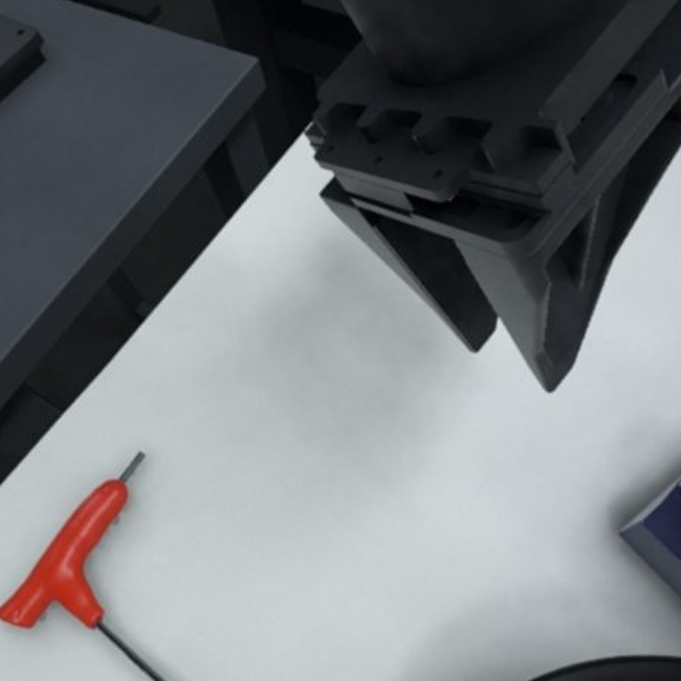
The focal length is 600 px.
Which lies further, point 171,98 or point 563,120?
point 171,98

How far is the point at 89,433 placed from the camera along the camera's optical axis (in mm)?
311

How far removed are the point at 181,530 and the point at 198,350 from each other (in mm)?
94

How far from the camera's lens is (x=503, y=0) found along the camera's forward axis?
11.6 cm

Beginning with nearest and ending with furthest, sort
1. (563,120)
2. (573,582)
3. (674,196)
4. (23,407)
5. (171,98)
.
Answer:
(563,120) → (573,582) → (674,196) → (23,407) → (171,98)

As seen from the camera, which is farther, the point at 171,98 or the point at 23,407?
the point at 171,98

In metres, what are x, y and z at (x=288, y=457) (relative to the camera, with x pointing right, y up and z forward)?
(-0.026, -0.057, 0.296)

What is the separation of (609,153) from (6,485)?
1.018ft

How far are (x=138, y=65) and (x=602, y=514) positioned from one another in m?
0.422

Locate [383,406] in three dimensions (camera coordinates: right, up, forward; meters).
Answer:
(0.021, -0.032, 0.303)

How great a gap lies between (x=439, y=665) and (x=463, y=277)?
0.161 m

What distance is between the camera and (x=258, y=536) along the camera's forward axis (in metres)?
0.282

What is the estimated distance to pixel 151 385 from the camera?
0.320 metres

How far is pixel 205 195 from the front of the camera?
4.894 ft

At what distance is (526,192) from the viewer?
4.56 inches

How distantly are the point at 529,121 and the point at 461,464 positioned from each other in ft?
0.662

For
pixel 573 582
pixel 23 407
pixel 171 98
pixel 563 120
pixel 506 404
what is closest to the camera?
pixel 563 120

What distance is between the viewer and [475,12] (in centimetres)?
11.7

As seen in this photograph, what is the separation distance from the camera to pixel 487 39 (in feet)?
0.399

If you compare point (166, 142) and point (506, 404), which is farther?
point (166, 142)

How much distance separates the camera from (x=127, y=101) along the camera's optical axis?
421 millimetres

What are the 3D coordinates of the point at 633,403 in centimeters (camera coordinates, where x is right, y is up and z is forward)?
(13.5, -2.9, 29.3)

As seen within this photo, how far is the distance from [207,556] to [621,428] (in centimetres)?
19.9
